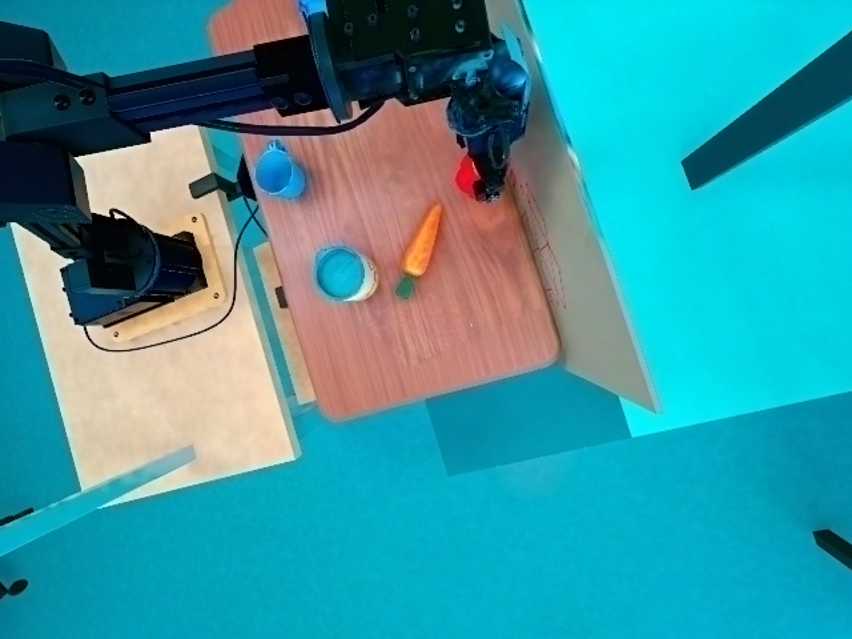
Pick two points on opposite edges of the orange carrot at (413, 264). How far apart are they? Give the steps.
Actual size ≈ 12.1 cm
Opposite edges: (403, 297), (434, 205)
Apparent size = √((434 − 403)² + (297 − 205)²) = 97 px
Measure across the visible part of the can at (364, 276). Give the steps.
Actual size ≈ 5.4 cm
Opposite edges: (358, 300), (369, 258)
Apparent size = √((369 − 358)² + (300 − 258)²) = 43 px
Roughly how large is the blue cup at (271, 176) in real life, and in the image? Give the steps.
Actual size ≈ 5.9 cm
Opposite edges: (258, 186), (294, 161)
Apparent size = √((294 − 258)² + (186 − 161)²) = 44 px
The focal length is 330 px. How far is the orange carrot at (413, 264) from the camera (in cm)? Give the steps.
Distance = focal length × actual size / apparent size = 330 × 12.1 / 97 = 41.2 cm
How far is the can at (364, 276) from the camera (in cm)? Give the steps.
Distance = focal length × actual size / apparent size = 330 × 5.4 / 43 = 41.4 cm
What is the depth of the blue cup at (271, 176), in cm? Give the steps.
Distance = focal length × actual size / apparent size = 330 × 5.9 / 44 = 44.3 cm
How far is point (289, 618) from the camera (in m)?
1.284
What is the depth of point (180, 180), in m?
0.505
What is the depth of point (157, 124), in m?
0.192
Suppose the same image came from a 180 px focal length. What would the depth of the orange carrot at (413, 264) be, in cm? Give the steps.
Distance = focal length × actual size / apparent size = 180 × 12.1 / 97 = 22.5 cm
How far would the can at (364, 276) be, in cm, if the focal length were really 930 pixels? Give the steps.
Distance = focal length × actual size / apparent size = 930 × 5.4 / 43 = 116.8 cm
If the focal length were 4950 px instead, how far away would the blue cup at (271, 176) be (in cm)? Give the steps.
Distance = focal length × actual size / apparent size = 4950 × 5.9 / 44 = 663.8 cm
